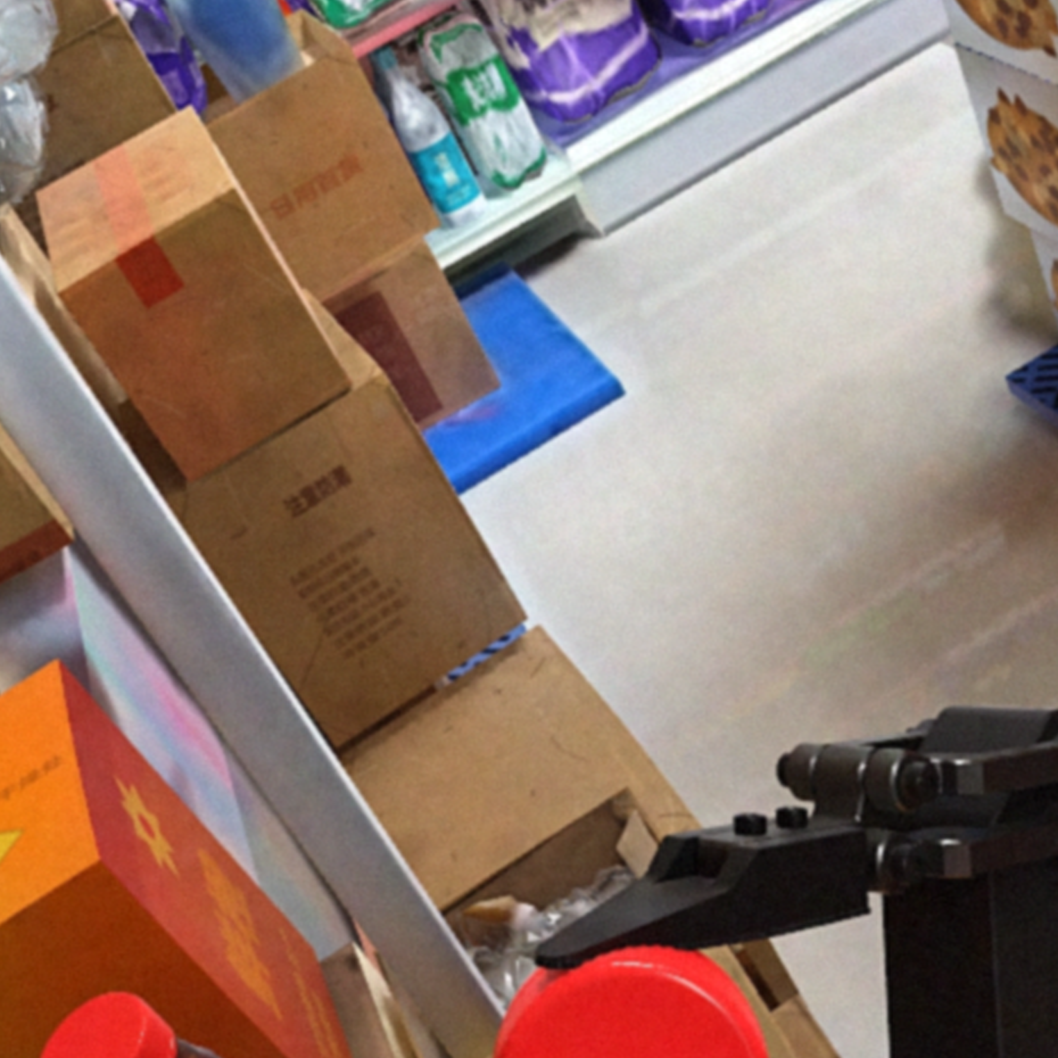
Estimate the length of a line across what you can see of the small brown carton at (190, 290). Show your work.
True size ≈ 18.7 cm
Endpoints: (95, 348), (272, 242)
Size in the image = √((272 − 95)² + (348 − 242)²) = 206 px
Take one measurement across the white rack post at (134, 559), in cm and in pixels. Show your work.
True size ≈ 4.3 cm
Endpoints: (109, 577), (181, 528)
Size in the image = √((181 − 109)² + (577 − 528)²) = 87 px
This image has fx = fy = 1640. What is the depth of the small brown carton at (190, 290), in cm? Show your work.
Depth = focal length × true size ÷ size in the image = 1640 × 18.7 ÷ 206 = 148.9 cm
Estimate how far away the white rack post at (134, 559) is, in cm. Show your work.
Depth = focal length × true size ÷ size in the image = 1640 × 4.3 ÷ 87 = 81.1 cm
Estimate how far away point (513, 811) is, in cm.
163.0
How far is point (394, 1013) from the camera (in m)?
1.304
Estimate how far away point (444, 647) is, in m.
1.772
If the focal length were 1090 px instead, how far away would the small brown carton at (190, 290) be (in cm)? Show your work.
Depth = focal length × true size ÷ size in the image = 1090 × 18.7 ÷ 206 = 98.9 cm
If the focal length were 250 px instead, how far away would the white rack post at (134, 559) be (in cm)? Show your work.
Depth = focal length × true size ÷ size in the image = 250 × 4.3 ÷ 87 = 12.4 cm
